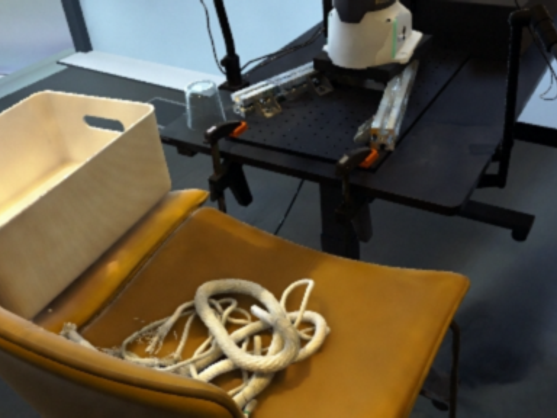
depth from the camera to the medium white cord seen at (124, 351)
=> 75.7 cm.
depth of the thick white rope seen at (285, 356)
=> 70.1 cm.
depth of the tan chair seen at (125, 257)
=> 89.8 cm.
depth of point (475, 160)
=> 97.9 cm.
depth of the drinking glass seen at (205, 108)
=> 112.8 cm.
